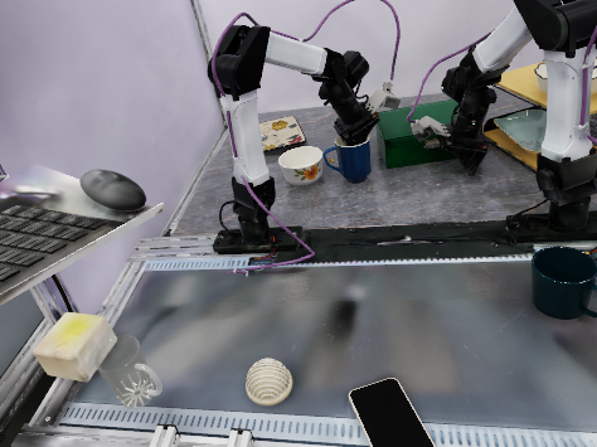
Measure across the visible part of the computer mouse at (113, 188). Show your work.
Actual size ≈ 5.4 cm
Opposite edges: (104, 206), (121, 173)
Size in the image = sqrt((121 - 104)^2 + (206 - 173)^2) = 37 px
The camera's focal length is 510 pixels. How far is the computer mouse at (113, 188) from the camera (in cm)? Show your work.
Depth = focal length * actual size / size in the image = 510 * 5.4 / 37 = 74.4 cm
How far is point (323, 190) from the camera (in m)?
1.275
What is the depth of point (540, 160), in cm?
92.3
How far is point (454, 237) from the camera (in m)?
1.017
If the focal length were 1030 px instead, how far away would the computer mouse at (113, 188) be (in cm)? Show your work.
Depth = focal length * actual size / size in the image = 1030 * 5.4 / 37 = 150.3 cm
